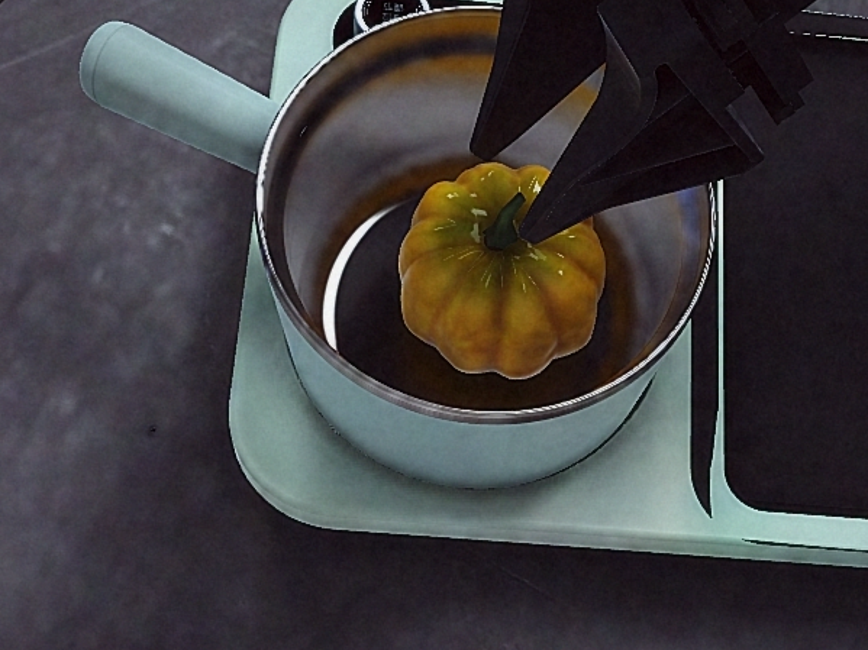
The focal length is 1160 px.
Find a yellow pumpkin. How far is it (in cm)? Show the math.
Location: (526, 296)
Edges: (398, 263), (605, 277)
Span in the image = sqrt((605 - 398)^2 + (277 - 263)^2) = 207 px
Actual span ≈ 7.9 cm
Distance from the camera = focal length * actual span / span in the image = 1160 * 7.9 / 207 = 44.3 cm
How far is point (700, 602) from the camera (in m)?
0.51
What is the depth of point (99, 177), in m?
0.54
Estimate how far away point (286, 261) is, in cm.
40.1
